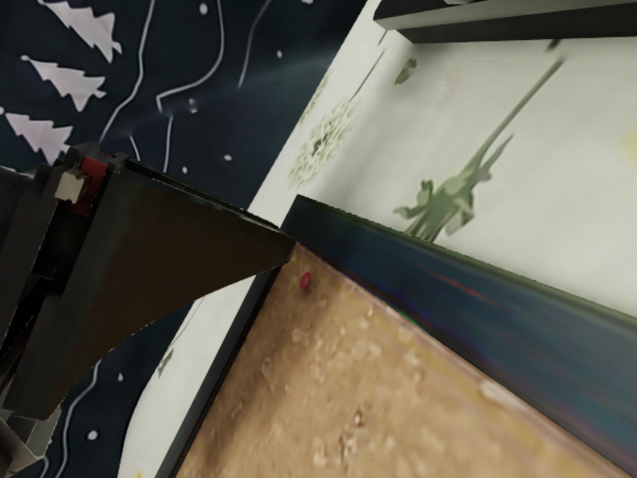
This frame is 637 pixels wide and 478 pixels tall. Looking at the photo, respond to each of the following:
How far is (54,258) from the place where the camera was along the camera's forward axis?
145 mm

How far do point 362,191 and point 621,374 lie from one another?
0.535ft

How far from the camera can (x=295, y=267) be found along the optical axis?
241 millimetres

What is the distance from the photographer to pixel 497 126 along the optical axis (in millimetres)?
164

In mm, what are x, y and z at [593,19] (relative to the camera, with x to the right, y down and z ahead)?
(85, -68, 134)

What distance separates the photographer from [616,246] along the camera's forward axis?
11.0 cm

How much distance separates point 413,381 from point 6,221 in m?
0.149

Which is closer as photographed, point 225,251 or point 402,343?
point 402,343

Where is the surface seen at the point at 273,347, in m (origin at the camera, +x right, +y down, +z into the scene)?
(-0.025, 0.059, 0.222)

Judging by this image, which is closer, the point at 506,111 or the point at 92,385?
the point at 506,111

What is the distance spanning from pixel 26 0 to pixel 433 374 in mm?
419

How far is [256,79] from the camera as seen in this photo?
1.344ft

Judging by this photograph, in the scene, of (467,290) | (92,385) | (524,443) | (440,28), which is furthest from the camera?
(92,385)

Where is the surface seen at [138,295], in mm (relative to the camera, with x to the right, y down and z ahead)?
(-70, 22, 154)

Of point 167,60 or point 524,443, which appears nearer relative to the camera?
point 524,443

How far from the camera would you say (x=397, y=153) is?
8.63 inches

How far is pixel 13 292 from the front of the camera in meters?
0.133

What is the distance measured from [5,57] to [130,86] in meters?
0.105

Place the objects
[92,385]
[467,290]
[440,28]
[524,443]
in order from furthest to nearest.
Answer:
[92,385] > [440,28] > [467,290] > [524,443]

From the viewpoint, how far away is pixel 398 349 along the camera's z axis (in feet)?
0.468

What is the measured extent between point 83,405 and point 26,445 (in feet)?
1.095

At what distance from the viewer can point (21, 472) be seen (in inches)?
15.33

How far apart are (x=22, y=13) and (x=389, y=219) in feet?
1.186
